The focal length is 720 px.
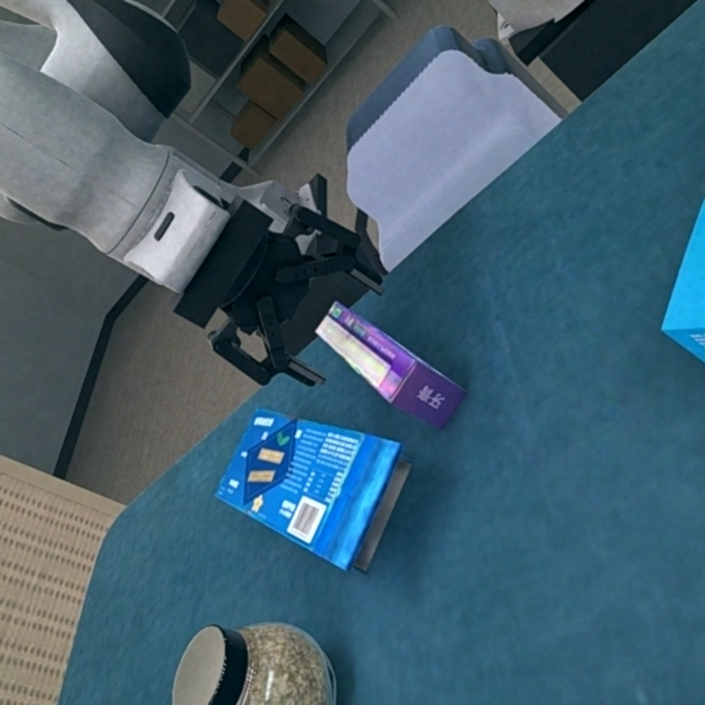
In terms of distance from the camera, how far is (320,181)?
1060 millimetres

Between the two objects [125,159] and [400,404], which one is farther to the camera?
[400,404]

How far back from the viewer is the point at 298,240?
951 millimetres

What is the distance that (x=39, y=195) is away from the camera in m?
0.478

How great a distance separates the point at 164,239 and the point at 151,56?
0.520ft

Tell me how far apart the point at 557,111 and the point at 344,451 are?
2.184ft

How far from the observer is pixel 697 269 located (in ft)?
1.291

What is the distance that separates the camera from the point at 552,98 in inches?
41.35

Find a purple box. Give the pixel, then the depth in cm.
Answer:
(351,330), 66.1 cm

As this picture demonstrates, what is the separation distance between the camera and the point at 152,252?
19.20 inches

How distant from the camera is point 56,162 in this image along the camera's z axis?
18.41 inches

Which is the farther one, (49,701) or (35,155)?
(49,701)

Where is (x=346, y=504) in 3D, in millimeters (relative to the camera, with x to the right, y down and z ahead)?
(-4, 112, 536)

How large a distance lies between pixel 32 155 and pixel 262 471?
33.5 cm

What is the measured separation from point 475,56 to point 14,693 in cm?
123.2

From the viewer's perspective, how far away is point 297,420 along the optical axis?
661 millimetres

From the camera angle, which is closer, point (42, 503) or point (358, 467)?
point (358, 467)

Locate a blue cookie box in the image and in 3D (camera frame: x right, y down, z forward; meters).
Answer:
[338,498], at (-0.011, 0.111, 0.547)

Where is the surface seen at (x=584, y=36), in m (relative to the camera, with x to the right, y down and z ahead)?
(0.235, -0.321, 0.735)
